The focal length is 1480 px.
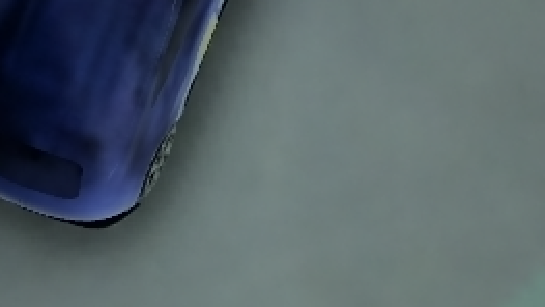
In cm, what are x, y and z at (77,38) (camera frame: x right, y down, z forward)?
(-2.5, -1.5, 19.1)

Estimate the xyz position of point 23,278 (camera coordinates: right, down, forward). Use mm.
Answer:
(-36, 18, 215)

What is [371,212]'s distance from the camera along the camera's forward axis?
0.21 m

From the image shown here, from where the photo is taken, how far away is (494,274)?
21.1 centimetres

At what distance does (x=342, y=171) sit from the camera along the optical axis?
213mm

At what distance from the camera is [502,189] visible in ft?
0.69

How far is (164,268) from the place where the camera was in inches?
8.40

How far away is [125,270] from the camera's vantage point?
214 mm

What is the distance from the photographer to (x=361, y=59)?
21.4cm

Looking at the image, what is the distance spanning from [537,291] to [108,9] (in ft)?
0.24

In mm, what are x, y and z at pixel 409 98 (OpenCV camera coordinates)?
(20, -8, 213)

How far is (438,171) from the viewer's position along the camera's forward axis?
212 millimetres

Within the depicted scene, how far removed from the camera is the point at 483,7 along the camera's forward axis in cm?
21.3
